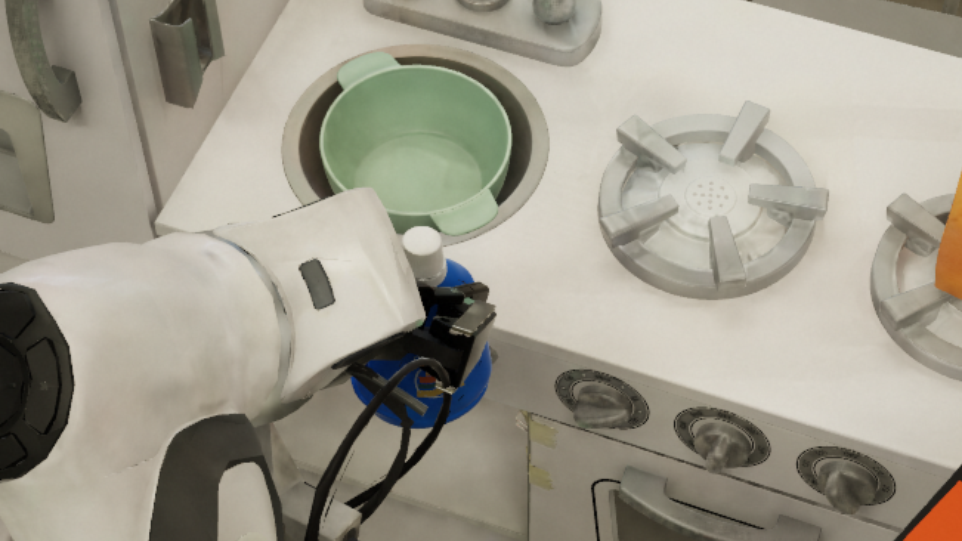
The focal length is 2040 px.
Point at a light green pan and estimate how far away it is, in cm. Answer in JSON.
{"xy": [442, 114], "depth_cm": 131.1}
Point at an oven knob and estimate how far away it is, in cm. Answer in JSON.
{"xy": [720, 436], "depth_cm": 118.2}
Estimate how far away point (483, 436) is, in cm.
144.8
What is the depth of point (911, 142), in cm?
126.8
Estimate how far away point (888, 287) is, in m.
1.19
